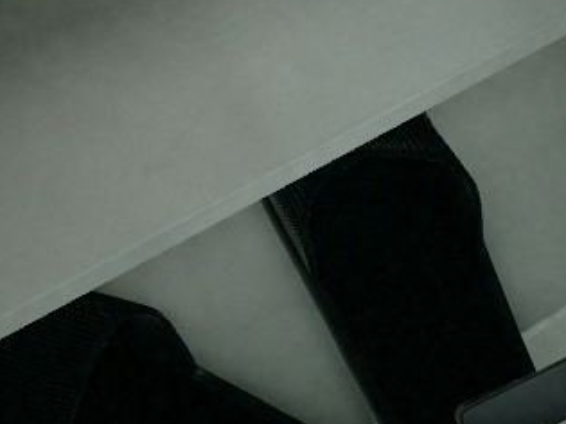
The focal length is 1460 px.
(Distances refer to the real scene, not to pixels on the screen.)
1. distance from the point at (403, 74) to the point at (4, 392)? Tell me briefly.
Looks like 259 mm.
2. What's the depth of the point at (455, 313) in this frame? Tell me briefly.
Looks like 715 mm.
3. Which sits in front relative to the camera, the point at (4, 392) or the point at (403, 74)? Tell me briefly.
It looks like the point at (403, 74) is nearer.
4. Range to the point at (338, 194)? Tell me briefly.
It's 760 mm away.
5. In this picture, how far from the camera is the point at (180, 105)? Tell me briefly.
The point at (180, 105) sits about 500 mm away.
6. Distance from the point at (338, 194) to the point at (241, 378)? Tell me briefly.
Estimated: 113 mm.
